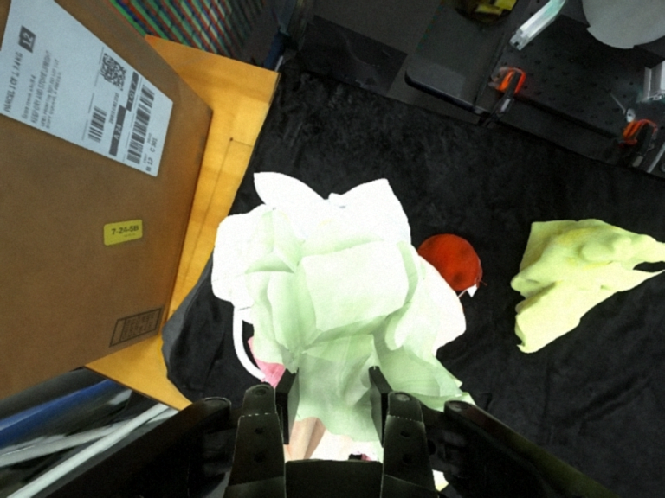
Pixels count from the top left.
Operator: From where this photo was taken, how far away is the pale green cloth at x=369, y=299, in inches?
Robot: Looks like 5.4 in.
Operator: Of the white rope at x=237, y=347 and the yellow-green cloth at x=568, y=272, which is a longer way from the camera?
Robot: The white rope.
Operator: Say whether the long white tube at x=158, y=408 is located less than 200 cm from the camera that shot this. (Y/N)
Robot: Y
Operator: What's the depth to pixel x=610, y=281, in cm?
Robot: About 28.9 cm.
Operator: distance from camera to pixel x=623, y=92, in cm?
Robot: I'd estimate 41.6 cm.
